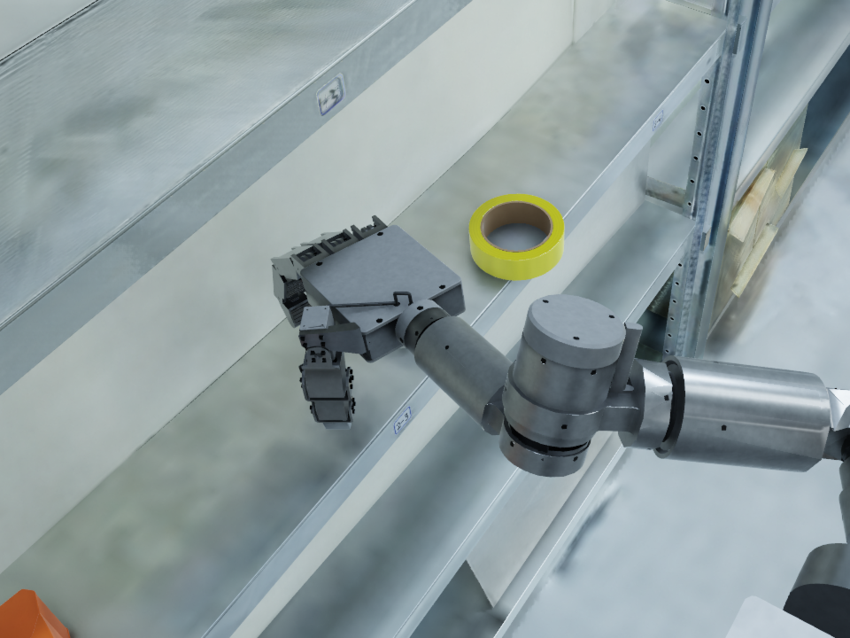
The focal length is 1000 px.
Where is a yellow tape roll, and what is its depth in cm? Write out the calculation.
Pixel: (502, 215)
Opposite edges: (469, 240), (563, 233)
Apparent span = √((563 - 469)² + (240 - 233)²) = 94 px
True span ≈ 10.3 cm
Distance from the camera = focal length × true span / apparent span = 1000 × 10.3 / 94 = 109.6 cm
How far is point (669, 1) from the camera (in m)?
1.455
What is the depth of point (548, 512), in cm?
176.9
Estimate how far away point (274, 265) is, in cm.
88.9
